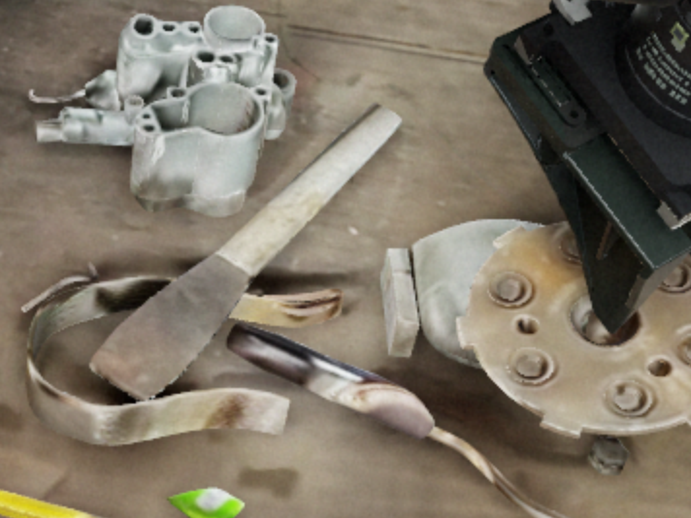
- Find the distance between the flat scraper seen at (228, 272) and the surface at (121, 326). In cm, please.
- ~6.1 cm.
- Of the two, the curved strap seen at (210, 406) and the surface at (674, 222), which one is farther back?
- The curved strap seen at (210, 406).
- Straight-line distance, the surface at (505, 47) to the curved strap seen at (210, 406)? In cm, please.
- ~20.9 cm.
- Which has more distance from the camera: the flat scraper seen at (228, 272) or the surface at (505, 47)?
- The flat scraper seen at (228, 272).
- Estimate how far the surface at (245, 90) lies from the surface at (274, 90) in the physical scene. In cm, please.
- ~3.6 cm.
